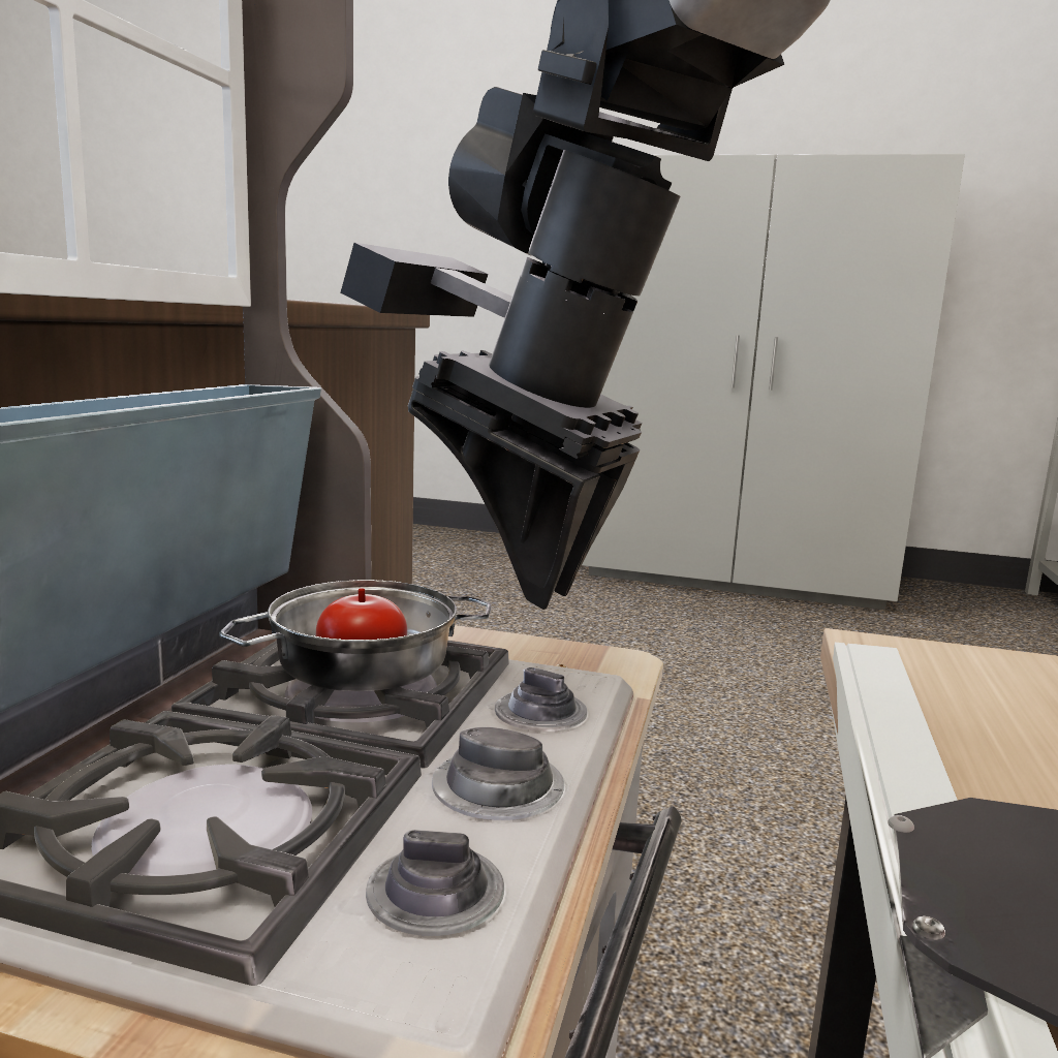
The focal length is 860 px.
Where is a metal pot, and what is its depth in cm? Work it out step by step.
Position in the image: (343, 663)
Edge pixels: (219, 635), (453, 635)
Size in the image = 453 − 219 = 234 px
True size ≈ 11.8 cm
Depth = focal length × true size ÷ size in the image = 860 × 11.8 ÷ 234 = 43.4 cm
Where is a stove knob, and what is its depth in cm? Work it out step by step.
Position in the image: (536, 689)
Edge pixels: (514, 689), (576, 704)
Size in the image = √((576 − 514)² + (704 − 689)²) = 64 px
True size ≈ 3.4 cm
Depth = focal length × true size ÷ size in the image = 860 × 3.4 ÷ 64 = 45.7 cm
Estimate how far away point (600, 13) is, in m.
0.332
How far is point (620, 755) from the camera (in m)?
0.442
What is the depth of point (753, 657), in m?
2.033
